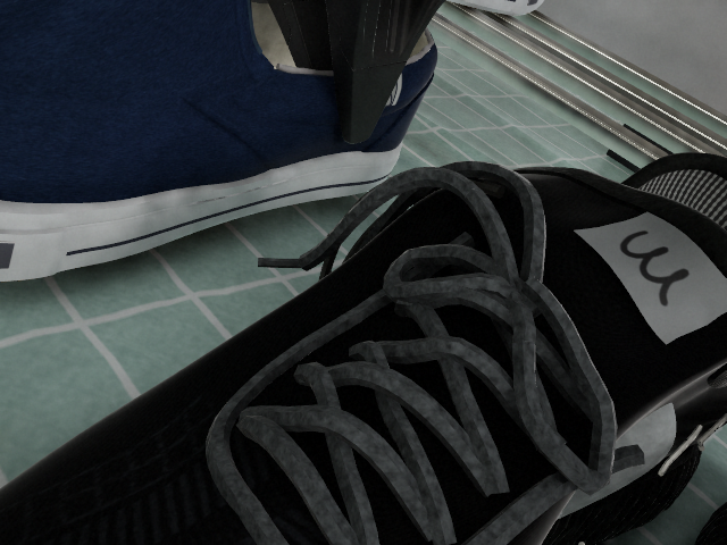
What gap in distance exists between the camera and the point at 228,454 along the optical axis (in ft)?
0.407

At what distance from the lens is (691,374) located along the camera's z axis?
14.2 centimetres

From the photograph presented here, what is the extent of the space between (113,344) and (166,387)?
0.252 feet

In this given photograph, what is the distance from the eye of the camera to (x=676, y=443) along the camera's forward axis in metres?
0.192

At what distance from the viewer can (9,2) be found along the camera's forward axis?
198mm

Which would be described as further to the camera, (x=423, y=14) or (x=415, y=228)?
(x=423, y=14)

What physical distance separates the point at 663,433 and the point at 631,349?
28 millimetres

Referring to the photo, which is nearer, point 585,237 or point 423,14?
point 585,237

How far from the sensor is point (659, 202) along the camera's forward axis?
16.0 cm

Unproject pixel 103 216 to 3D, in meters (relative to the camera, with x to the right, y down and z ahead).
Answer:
(-0.078, -0.017, 0.214)

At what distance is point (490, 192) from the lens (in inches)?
6.33

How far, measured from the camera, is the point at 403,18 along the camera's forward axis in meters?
0.250

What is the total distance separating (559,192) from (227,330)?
0.393ft

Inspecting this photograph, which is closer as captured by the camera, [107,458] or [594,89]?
[107,458]

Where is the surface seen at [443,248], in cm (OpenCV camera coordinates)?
(1.7, -0.5, 14.8)

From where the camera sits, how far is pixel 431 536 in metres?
0.120

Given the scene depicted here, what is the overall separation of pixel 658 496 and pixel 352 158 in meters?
0.172
